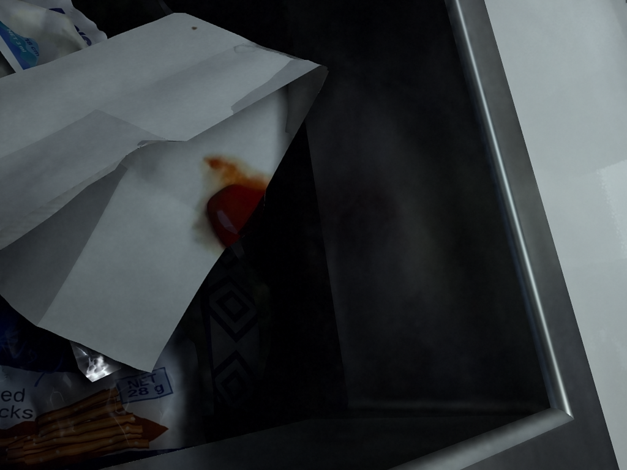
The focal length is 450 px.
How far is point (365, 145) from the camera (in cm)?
16.1
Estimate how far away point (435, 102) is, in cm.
13.7
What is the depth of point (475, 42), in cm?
13.2
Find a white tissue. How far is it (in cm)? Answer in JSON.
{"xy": [102, 125], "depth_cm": 14.5}
